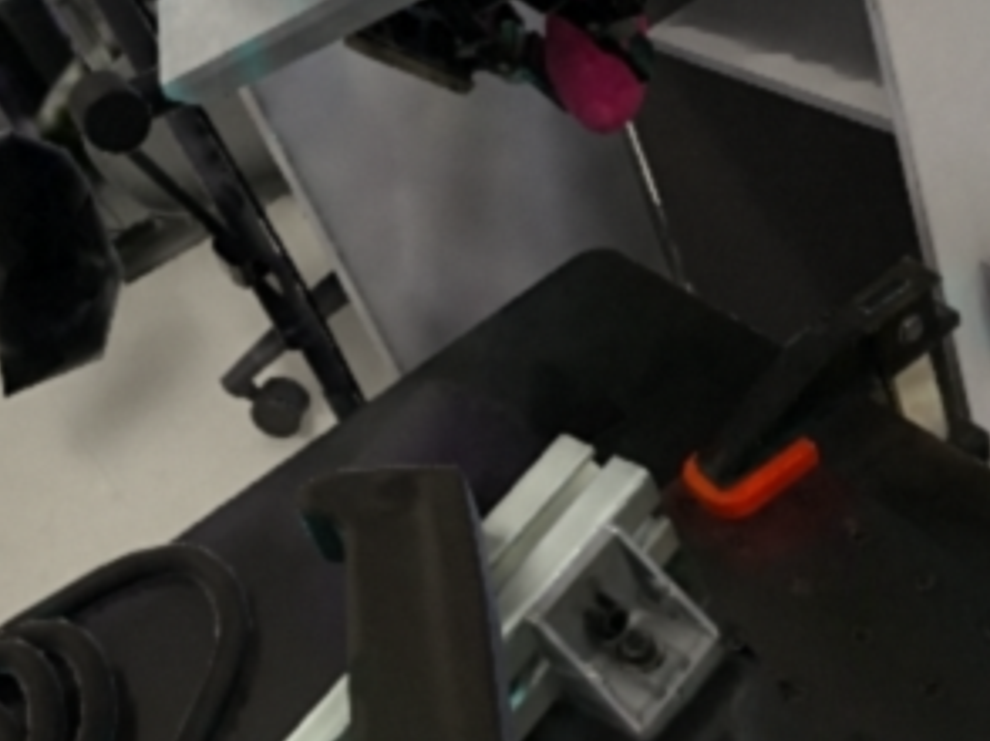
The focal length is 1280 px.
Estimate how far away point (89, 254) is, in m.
1.74
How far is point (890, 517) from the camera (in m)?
0.40
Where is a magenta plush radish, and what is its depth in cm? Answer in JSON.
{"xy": [574, 79], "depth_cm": 54.2}
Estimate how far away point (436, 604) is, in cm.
34.7
